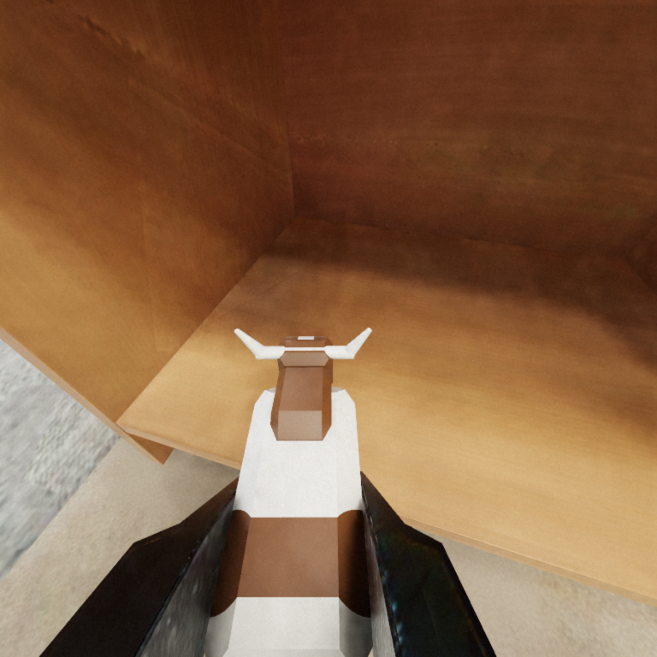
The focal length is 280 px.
point <17, 263> to the ox at <309, 600> dist (cm) ... 15.1
nearer item, point <594, 18> vs point <17, 263> ... point <17, 263>
point <485, 462> farther than the ox at <309, 600> by (cm) ... 10.2
point <462, 263>-point <139, 514> closer to camera ... point <139, 514>
3D distance between point <139, 514> and point <116, 88> (cm) ... 25.0
point <116, 88>/point <635, 342> farther from lens ... point <635, 342>
